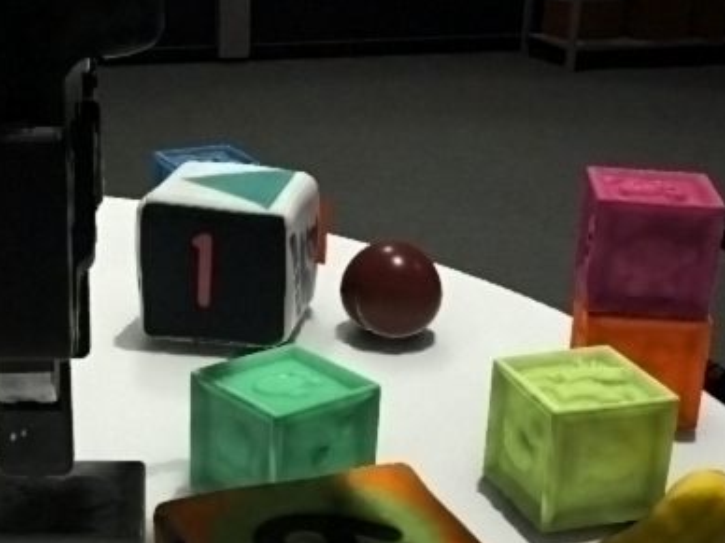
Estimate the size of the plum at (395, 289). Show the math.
True size ~ 5.3 cm
Endpoints: (340, 289), (442, 289)
Size in pixels = 442 - 340 = 102 px
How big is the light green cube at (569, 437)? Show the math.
True size ~ 7.4 cm
Endpoints: (486, 430), (672, 447)
Size in pixels = sqrt((672 - 486)**2 + (447 - 430)**2) = 187 px
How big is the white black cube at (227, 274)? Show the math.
True size ~ 10.0 cm
Endpoints: (222, 343), (236, 164)
Size in pixels = sqrt((236 - 222)**2 + (343 - 164)**2) = 180 px
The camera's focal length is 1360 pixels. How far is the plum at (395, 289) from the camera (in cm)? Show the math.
Depth = focal length * true size / size in pixels = 1360 * 5.3 / 102 = 70.7 cm
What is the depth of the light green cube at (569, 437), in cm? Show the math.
Depth = focal length * true size / size in pixels = 1360 * 7.4 / 187 = 53.8 cm
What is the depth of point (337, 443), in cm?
53.2
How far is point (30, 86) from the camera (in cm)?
35.6
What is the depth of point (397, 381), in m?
0.668
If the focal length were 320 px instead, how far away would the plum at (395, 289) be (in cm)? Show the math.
Depth = focal length * true size / size in pixels = 320 * 5.3 / 102 = 16.6 cm
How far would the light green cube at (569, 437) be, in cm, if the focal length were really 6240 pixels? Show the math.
Depth = focal length * true size / size in pixels = 6240 * 7.4 / 187 = 246.9 cm
